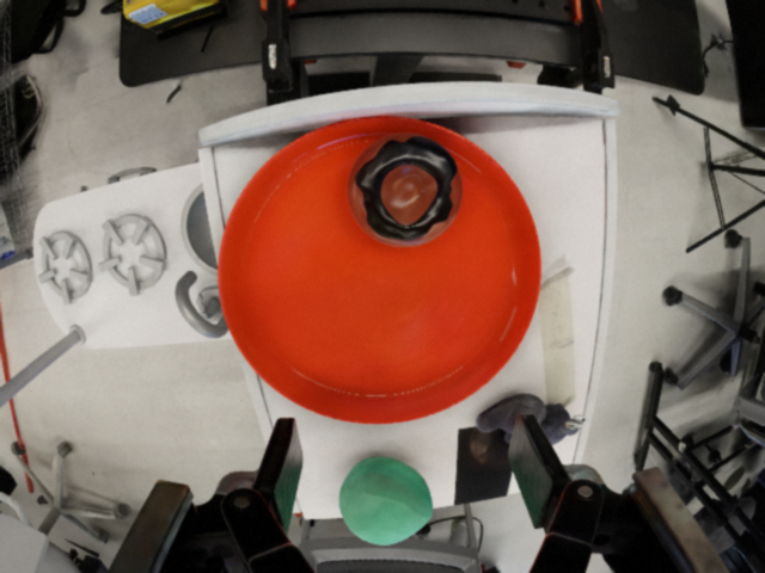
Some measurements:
How far are you from the green rounded toy near (x=398, y=496)? Measure from the fingertips. No need to be exact.

13 cm

How far are you from the brown toy doughnut? Measure from the fingertips. No need to be exact.

11 cm

How far are you from point (x=441, y=418)? Measure from the fingertips. No need to be exact.

14 cm

How far are you from point (x=181, y=48)? Measure from the fingertips. No need to be exact.

34 cm

How far are you from point (x=564, y=376)? Measure from the fingertips. No need to be exact.

17 cm

